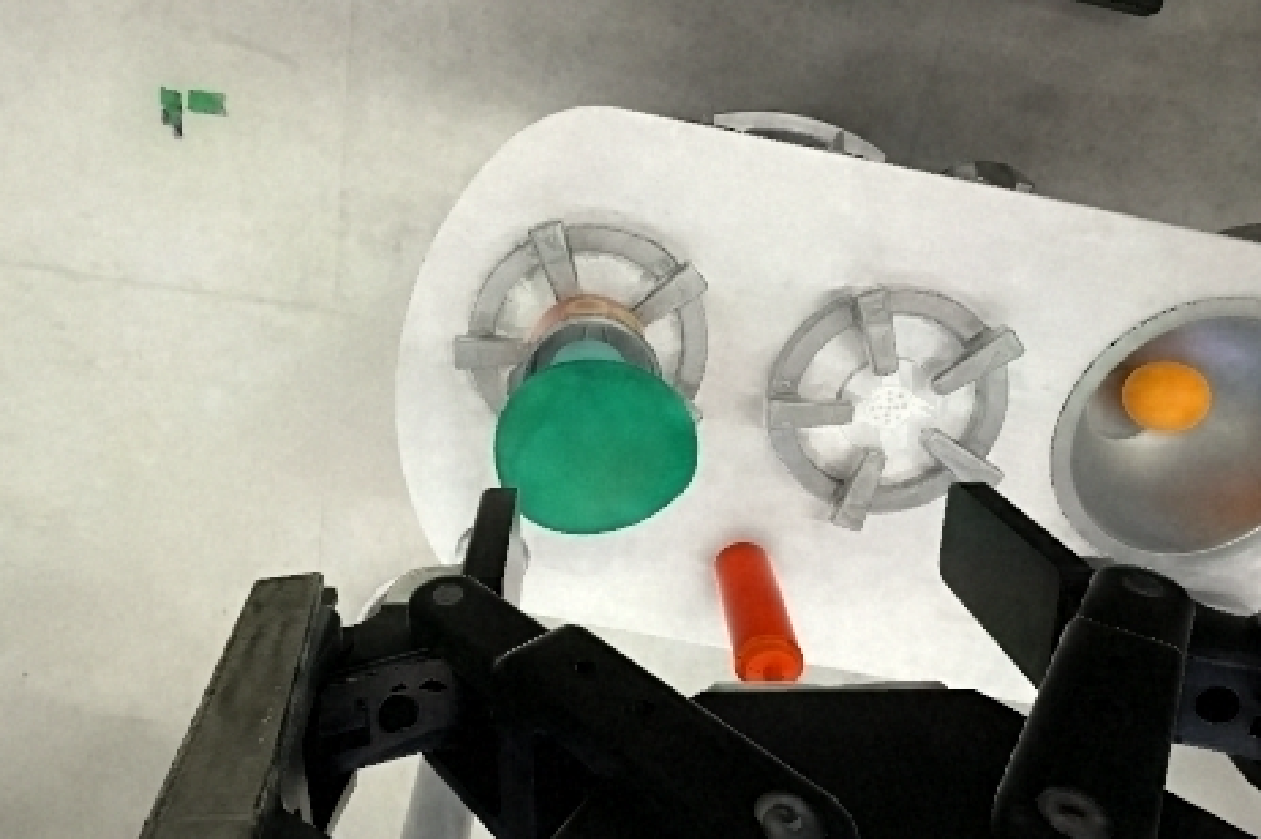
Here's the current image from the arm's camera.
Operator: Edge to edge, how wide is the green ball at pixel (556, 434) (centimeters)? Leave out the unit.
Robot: 6.9
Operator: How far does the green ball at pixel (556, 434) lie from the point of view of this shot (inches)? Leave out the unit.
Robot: 9.6
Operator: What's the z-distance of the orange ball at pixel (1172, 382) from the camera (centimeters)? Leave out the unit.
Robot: 45.8
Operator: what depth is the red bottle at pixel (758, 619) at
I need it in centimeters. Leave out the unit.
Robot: 39.3
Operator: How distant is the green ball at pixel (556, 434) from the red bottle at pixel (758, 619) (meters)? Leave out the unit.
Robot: 0.209
